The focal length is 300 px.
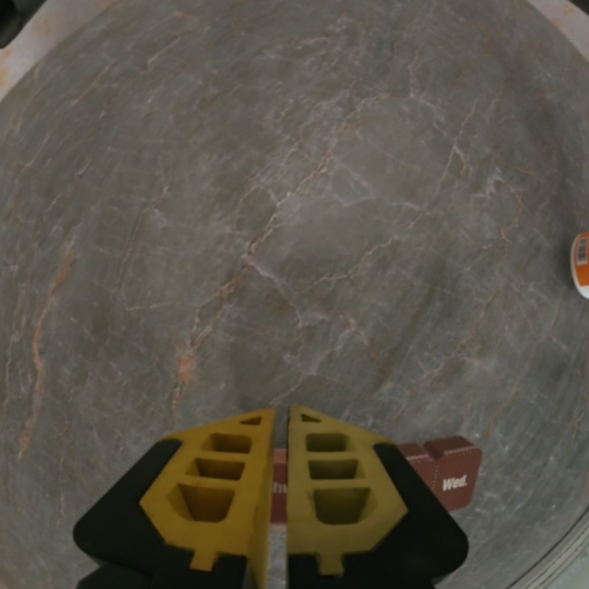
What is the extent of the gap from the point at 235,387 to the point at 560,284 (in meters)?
0.21

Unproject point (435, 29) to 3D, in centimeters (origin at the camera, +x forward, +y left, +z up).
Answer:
(15.3, -11.4, 21.4)

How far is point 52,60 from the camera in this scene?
0.15 metres

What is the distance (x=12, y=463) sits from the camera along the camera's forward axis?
13.5 cm

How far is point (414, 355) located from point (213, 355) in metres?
0.10

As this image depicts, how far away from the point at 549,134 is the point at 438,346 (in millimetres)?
199

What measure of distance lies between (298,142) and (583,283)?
0.19 meters

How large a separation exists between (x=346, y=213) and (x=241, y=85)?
104 mm

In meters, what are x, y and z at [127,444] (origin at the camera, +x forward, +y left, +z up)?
(0.138, 0.097, -0.086)

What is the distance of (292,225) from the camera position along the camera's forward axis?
144mm

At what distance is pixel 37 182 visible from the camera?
0.476 ft

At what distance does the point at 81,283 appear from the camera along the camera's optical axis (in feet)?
0.47

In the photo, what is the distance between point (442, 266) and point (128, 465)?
8.32 inches

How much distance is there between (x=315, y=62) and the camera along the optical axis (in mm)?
149

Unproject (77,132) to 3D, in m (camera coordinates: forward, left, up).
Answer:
(0.147, 0.151, 0.113)

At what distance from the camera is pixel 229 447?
0.07 m

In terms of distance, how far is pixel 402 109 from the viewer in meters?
0.15

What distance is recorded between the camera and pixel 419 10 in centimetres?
15.4
